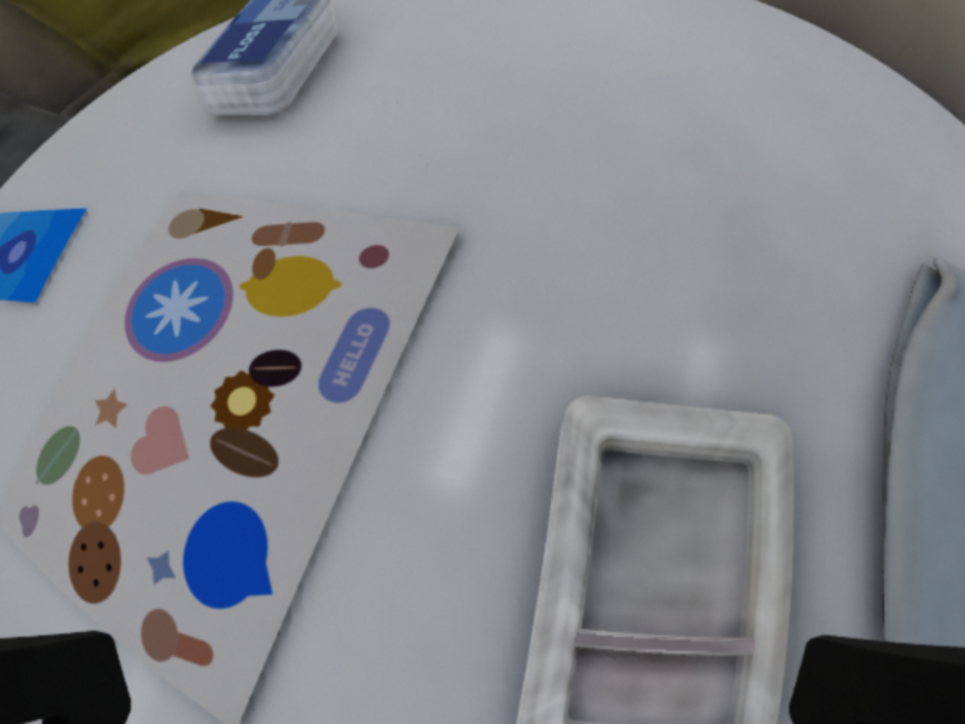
Input: Should you shift left or right to be lined up with the white sticker sheet @ x=115, y=506?
A) right B) left
Output: B
Input: Say which of the white rectangular container @ x=646, y=623 and the bright blue sachet @ x=10, y=251 is closer to the gripper's fingertips.
A) the white rectangular container B) the bright blue sachet
Output: A
Input: Moving forward 0.08 metres along where it's aimed, does the hand stay short of the white sticker sheet @ x=115, y=506?
A) Yes B) No
Output: A
Input: At what distance from the camera does the small white box @ x=260, y=56 appear?
A) 2.01 metres B) 0.27 metres C) 1.02 metres D) 0.52 metres
Output: B
Input: Operator question: how far should I jog the arm left/right and up/down to center on the small white box @ x=260, y=56?
A) left: 0.11 metres, up: 0.19 metres B) right: 0.11 metres, up: 0.19 metres C) left: 0.11 metres, down: 0.19 metres D) right: 0.11 metres, down: 0.19 metres
Output: A
